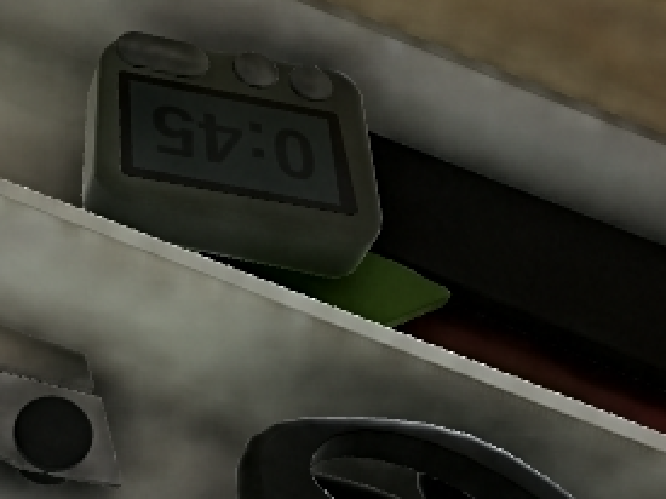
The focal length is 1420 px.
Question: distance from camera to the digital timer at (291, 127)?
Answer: approximately 35.4cm

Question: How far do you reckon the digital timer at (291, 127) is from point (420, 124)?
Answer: approximately 5.2cm

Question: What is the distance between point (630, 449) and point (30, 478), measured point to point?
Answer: approximately 13.4cm

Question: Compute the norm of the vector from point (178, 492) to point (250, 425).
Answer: approximately 2.5cm

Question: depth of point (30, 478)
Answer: approximately 31.3cm

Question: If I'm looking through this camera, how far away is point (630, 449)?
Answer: approximately 32.7cm

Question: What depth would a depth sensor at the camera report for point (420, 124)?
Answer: approximately 39.4cm

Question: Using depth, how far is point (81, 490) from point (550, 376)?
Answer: approximately 12.7cm

